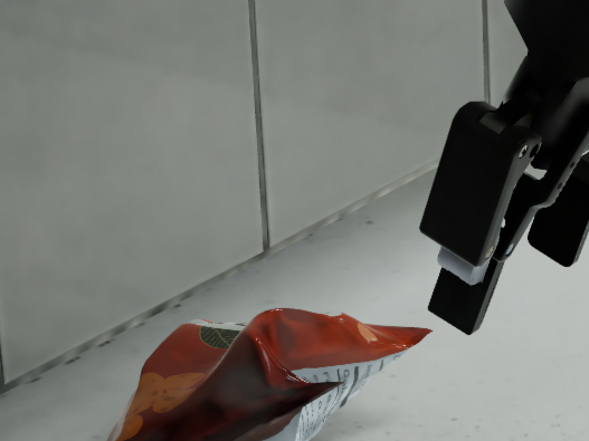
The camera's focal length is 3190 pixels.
Prompt: Of the point at <523, 10> and the point at <3, 399>, which sits deeper in the scene?
Response: the point at <3, 399>

Prompt: i need the depth for the point at <3, 67>
I need it in feet.
Response: around 5.0 ft

Prompt: What's the distance to the point at <113, 9> from the camera position (feet)?
Response: around 5.2 ft

Prompt: Depth estimate for the point at <46, 297>, please. I need it in feet.
Response: around 5.2 ft

Prompt: Estimate the camera's range to the point at <70, 0>. I need it in feet.
Response: around 5.1 ft

